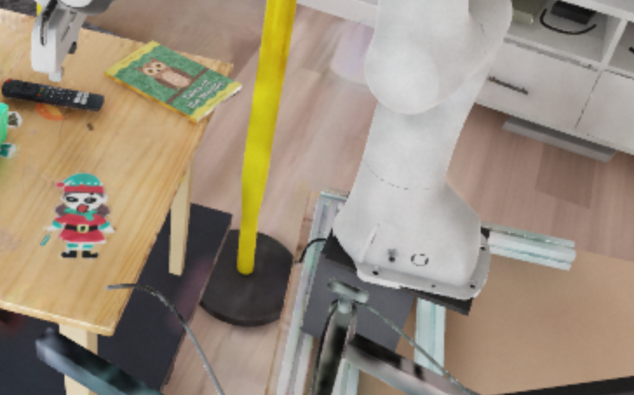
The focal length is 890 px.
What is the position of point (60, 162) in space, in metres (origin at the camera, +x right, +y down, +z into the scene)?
(-0.370, -0.050, 1.268)

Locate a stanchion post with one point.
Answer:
(236,286)

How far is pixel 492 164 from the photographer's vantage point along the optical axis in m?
3.023

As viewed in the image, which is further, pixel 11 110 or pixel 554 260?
pixel 554 260

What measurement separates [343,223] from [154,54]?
1.617 feet

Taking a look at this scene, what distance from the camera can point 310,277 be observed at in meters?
1.447

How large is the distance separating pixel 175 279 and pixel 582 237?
1529 mm

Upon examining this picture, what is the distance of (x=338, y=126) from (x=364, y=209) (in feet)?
6.112

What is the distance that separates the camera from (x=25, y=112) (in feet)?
4.382

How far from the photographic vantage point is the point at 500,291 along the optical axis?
5.039 ft

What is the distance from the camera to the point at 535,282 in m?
1.566

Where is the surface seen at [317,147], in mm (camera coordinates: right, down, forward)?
(2, -168, 2925)

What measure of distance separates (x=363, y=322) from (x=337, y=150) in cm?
167.3

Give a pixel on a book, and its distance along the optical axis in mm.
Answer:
(176,84), 1441 mm

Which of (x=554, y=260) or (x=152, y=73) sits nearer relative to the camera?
(x=152, y=73)

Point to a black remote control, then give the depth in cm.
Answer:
(23, 91), 134.3 cm

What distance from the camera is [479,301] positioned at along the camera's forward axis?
1.510m

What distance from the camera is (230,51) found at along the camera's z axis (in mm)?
3240

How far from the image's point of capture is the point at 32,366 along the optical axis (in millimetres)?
1584
